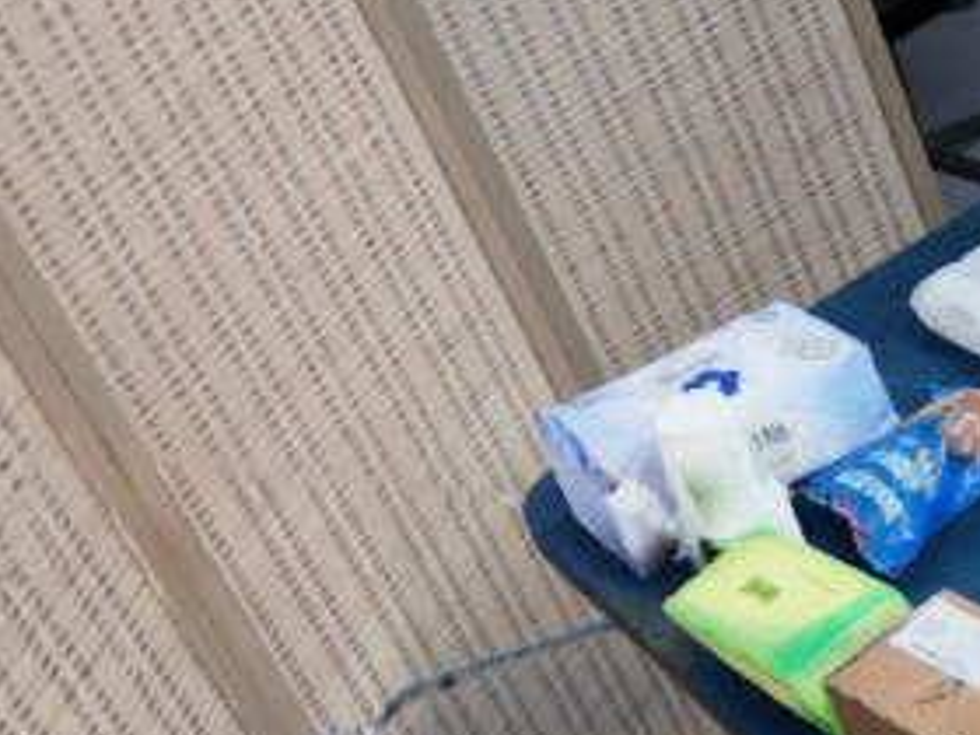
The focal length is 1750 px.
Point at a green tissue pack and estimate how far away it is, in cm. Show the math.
Pixel: (789, 617)
Edge pixels: (750, 678), (832, 559)
Span in pixels = sqrt((832 - 750)^2 + (678 - 559)^2) = 145 px
Physical span: about 8.8 cm
Distance from the camera = focal length * physical span / span in pixels = 1750 * 8.8 / 145 = 106.2 cm
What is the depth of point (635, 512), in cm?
118.7
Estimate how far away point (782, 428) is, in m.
1.189
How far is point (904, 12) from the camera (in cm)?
273.0
